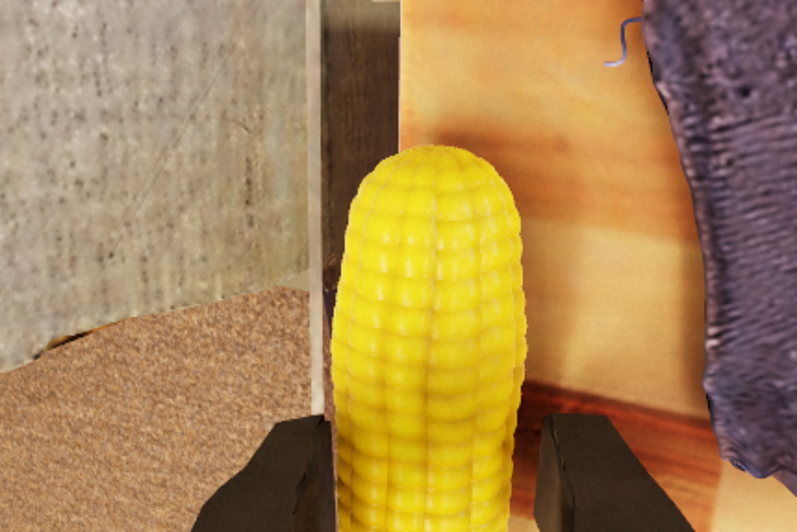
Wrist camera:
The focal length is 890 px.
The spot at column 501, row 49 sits 15 cm from the camera.
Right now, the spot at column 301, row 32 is 10 cm from the gripper tips.
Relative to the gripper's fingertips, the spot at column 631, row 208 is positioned 3 cm right, 5 cm up and 1 cm forward.
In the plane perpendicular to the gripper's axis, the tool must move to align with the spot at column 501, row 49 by 1 cm right and 7 cm up.
